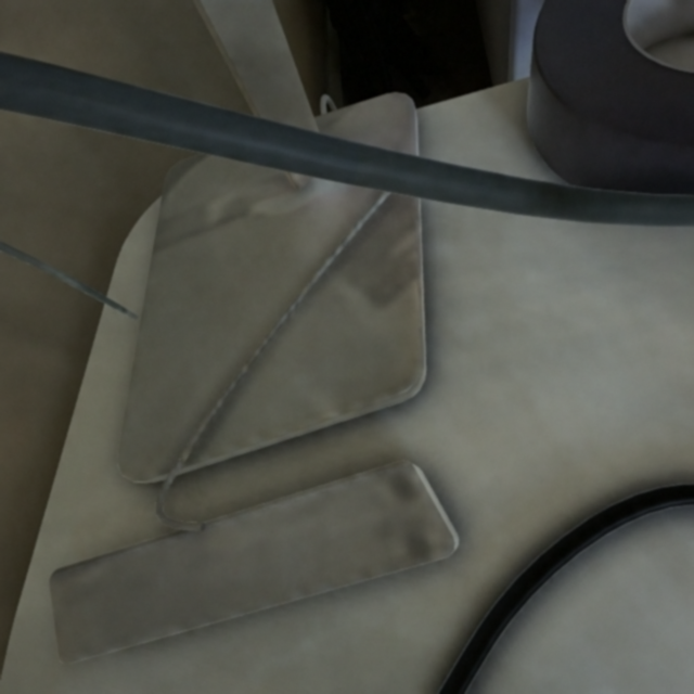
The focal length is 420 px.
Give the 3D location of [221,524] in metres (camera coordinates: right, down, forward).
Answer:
(-0.054, 0.076, 0.180)

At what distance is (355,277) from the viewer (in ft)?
0.72

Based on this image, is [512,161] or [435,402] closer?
[435,402]

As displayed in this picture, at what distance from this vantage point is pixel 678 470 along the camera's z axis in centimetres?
16.1

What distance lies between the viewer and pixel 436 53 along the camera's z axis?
1.33 m

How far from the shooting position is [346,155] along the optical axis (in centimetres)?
9.0

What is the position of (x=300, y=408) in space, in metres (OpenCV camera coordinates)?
(-0.022, 0.030, 0.202)

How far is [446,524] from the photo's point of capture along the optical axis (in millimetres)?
156

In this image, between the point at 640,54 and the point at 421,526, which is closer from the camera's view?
the point at 421,526

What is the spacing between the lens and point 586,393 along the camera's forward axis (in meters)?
0.18

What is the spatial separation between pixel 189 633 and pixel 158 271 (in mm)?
199

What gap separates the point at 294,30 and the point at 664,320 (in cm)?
114.9

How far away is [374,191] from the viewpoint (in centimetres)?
23.5

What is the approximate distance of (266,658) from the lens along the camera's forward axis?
182 millimetres

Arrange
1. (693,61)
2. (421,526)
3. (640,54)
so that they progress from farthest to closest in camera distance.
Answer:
(693,61) > (640,54) > (421,526)

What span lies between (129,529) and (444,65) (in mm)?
1514

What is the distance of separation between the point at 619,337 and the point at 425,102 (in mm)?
1325

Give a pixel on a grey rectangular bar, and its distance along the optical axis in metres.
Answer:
[240,556], 0.173 metres
